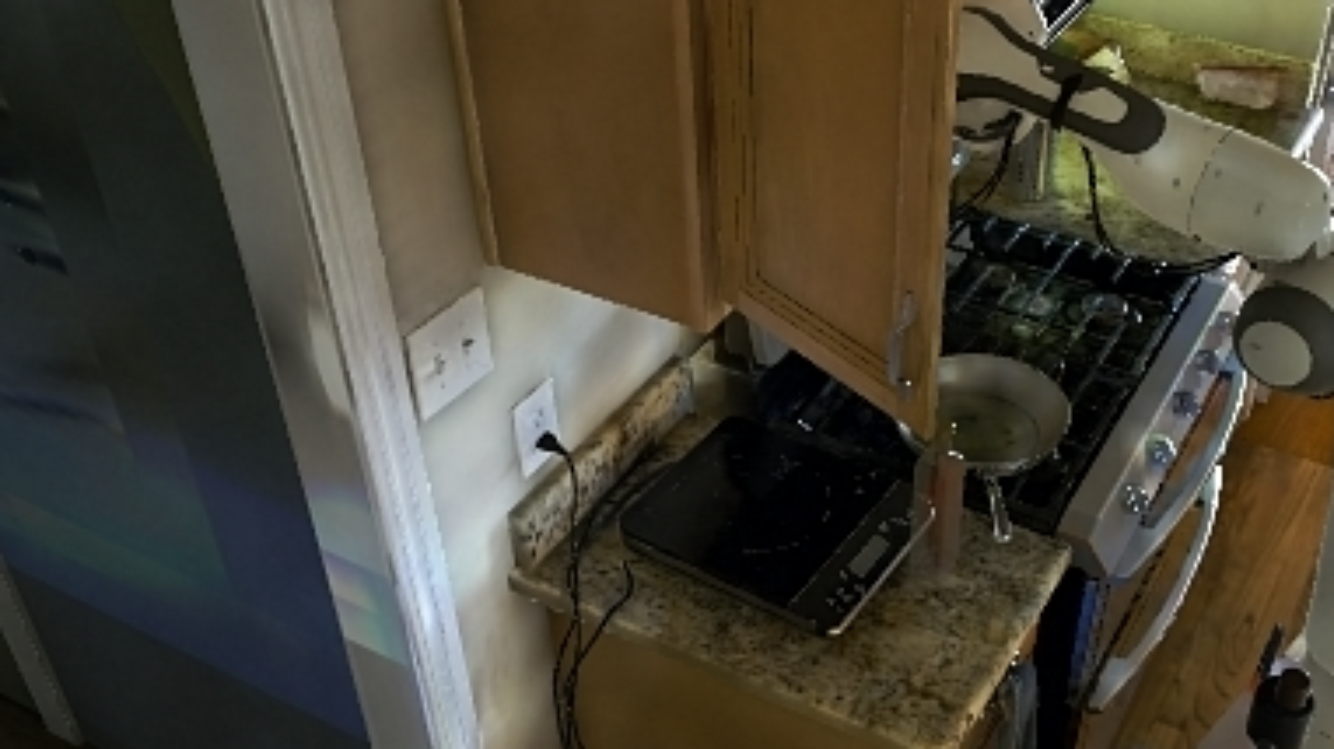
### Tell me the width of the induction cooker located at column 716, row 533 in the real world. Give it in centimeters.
About 35 cm.

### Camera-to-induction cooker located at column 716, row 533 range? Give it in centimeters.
About 200 cm.

